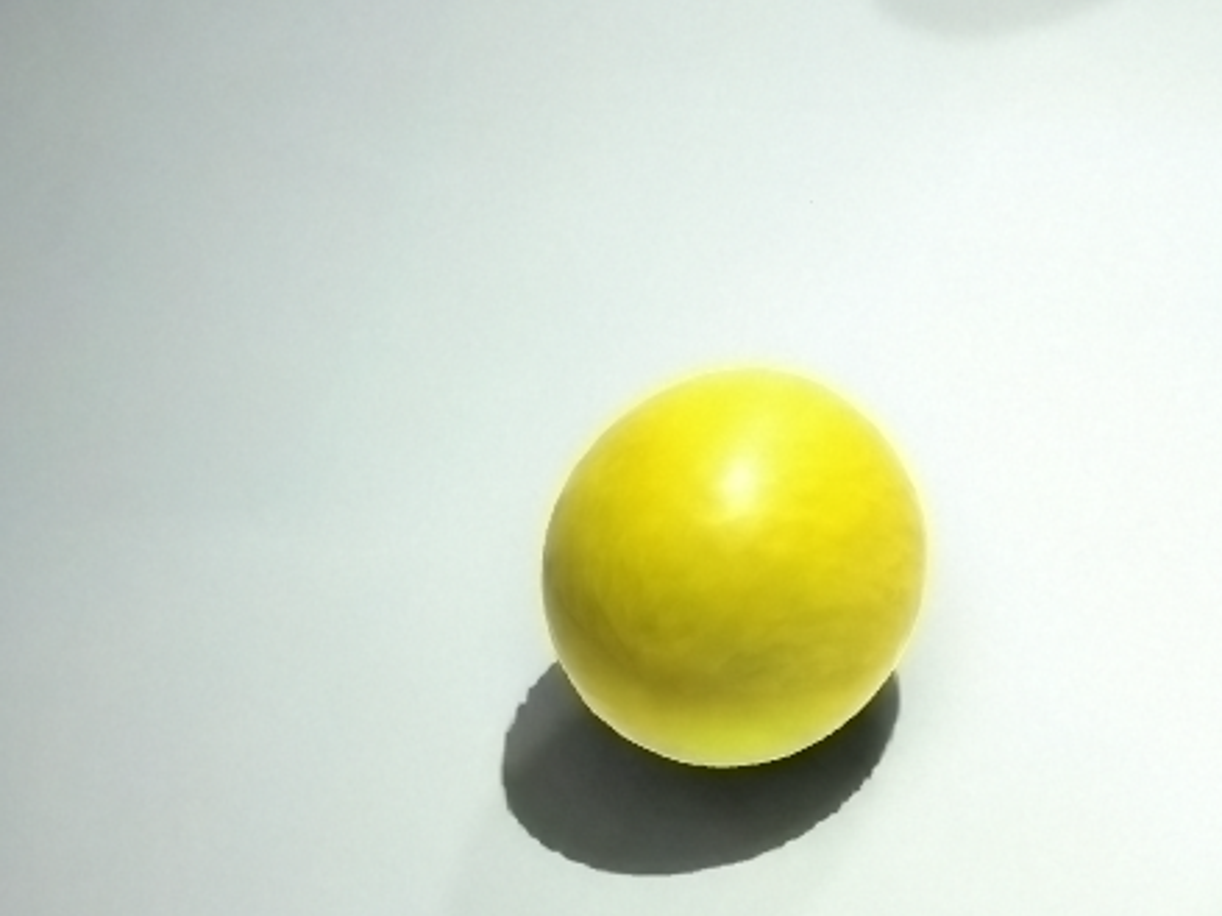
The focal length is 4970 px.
| grip width for the yellow lemon | 57 millimetres. |
| sensor-to-yellow lemon distance | 686 millimetres. |
